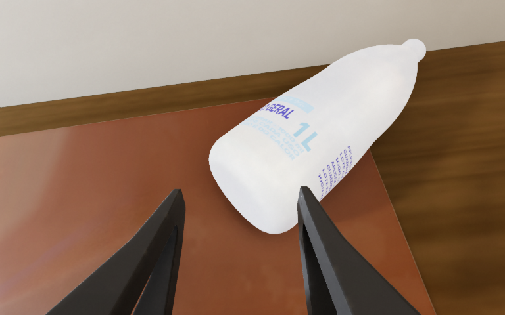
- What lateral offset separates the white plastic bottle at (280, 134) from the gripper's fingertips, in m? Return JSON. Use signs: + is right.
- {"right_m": 0.023}
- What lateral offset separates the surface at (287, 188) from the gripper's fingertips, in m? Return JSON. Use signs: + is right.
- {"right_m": 0.027}
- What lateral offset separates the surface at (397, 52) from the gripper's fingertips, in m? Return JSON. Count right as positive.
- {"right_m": 0.130}
